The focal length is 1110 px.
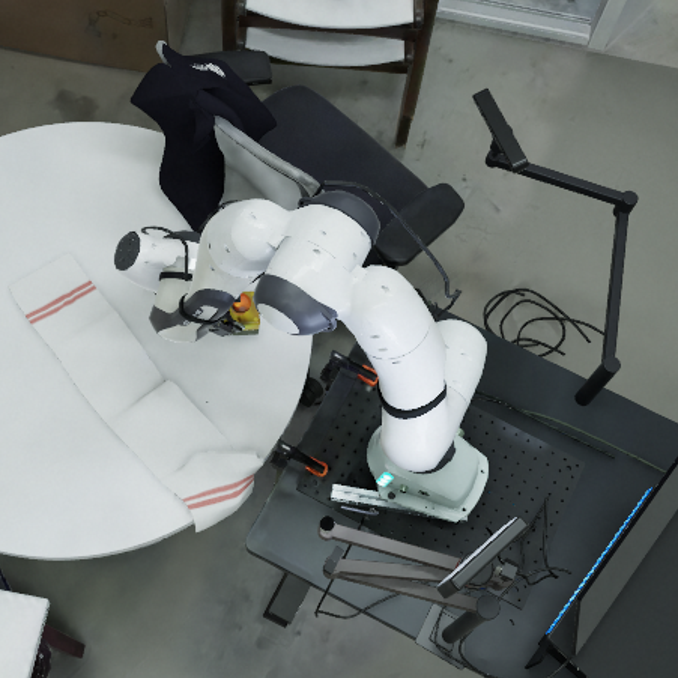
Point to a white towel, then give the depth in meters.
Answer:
[152,409], 2.081 meters

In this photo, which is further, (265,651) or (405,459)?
(265,651)

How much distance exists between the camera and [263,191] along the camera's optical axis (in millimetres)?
2278

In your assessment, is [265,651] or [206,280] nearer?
[206,280]

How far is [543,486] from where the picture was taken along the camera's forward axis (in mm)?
2085

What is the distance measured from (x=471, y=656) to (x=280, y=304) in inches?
32.89

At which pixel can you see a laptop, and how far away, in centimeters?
(626,608), 191.1 centimeters

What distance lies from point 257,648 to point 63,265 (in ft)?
3.49

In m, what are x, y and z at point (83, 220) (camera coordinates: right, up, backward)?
(-0.518, 0.241, -2.236)

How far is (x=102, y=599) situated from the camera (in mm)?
2683

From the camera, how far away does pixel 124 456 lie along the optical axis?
81.11 inches

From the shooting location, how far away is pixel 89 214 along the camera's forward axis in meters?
2.24

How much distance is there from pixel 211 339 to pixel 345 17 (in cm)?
97.2

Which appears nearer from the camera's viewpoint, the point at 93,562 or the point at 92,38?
the point at 93,562

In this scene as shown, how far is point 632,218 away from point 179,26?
1.44 m

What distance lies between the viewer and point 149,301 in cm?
218.1

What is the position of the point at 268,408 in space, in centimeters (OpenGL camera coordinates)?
(-13.5, -13.1, -211.9)

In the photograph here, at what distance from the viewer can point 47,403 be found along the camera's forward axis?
2085 millimetres

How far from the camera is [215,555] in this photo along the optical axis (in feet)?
9.01
